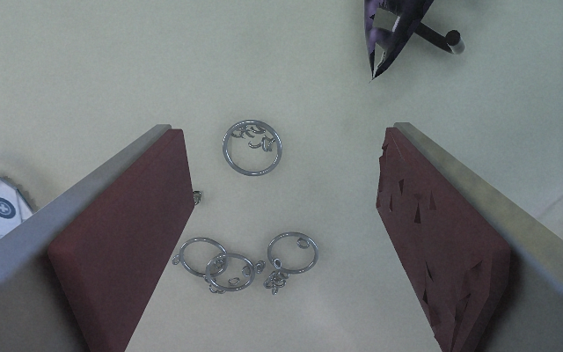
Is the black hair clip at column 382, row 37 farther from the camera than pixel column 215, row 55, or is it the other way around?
pixel column 215, row 55

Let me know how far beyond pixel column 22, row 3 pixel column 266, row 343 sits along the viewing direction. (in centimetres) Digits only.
7.3

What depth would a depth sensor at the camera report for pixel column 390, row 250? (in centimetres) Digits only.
15.8

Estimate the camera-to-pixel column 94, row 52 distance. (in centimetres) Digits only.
12.7

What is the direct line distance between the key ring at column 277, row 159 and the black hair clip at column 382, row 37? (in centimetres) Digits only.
6.4

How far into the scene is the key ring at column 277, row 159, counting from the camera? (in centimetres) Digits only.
13.9

